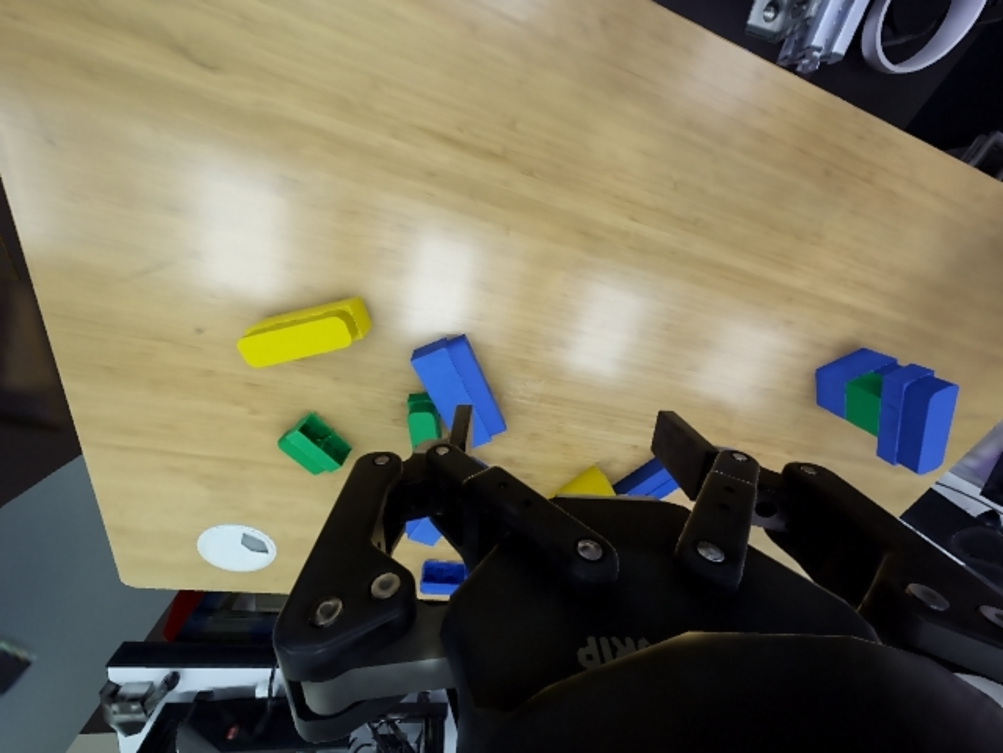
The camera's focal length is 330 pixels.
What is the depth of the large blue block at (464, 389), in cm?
34.7
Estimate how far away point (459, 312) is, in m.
0.346
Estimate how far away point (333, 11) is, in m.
0.239
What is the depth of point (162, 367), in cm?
33.5
